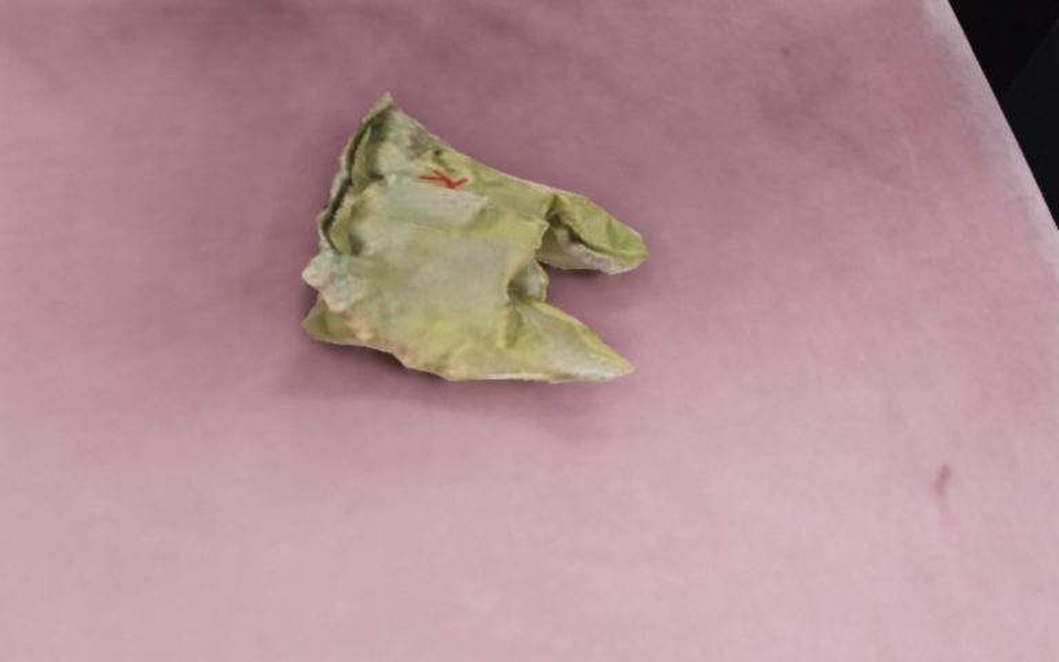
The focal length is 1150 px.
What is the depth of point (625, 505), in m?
0.34
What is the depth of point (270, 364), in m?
0.35
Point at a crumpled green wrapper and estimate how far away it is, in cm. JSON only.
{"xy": [455, 253], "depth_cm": 33.7}
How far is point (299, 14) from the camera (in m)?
0.42
